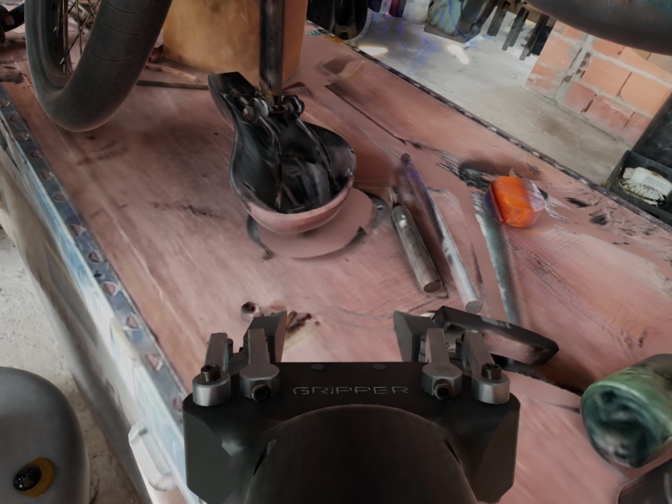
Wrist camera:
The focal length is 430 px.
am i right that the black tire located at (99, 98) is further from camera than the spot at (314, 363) yes
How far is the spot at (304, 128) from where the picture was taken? 41.9 cm
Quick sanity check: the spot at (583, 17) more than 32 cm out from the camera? no
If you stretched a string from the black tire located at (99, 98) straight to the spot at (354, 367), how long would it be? 37.4 cm
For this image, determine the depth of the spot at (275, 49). 39.4 cm
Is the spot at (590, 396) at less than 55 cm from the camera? yes
